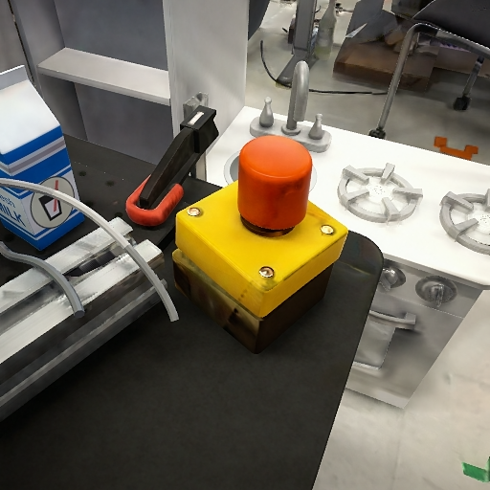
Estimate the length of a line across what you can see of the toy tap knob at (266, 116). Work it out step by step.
Actual size: about 5.4 cm
Opposite edges: (266, 97), (266, 127)
Size in pixels = 127 - 97 = 30 px
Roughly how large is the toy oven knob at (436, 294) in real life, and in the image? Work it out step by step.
Actual size: about 3.2 cm
Opposite edges: (431, 299), (447, 286)
Size in pixels = sqrt((447 - 431)^2 + (299 - 286)^2) = 21 px
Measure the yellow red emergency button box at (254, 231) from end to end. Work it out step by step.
Actual size: about 9.6 cm
Opposite edges: (215, 192), (322, 298)
Size in pixels = sqrt((322 - 215)^2 + (298 - 192)^2) = 151 px
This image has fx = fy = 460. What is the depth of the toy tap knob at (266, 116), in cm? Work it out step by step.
Distance from the camera = focal length * actual size / size in pixels = 460 * 5.4 / 30 = 82.8 cm
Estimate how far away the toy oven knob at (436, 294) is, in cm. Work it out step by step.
Distance from the camera = focal length * actual size / size in pixels = 460 * 3.2 / 21 = 70.1 cm
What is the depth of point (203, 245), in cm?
25.0
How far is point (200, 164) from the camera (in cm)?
38.0
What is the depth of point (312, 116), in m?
1.79
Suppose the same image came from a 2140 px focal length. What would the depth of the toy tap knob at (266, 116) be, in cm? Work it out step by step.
Distance from the camera = focal length * actual size / size in pixels = 2140 * 5.4 / 30 = 385.2 cm
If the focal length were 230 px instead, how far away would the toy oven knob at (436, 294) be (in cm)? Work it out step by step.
Distance from the camera = focal length * actual size / size in pixels = 230 * 3.2 / 21 = 35.0 cm
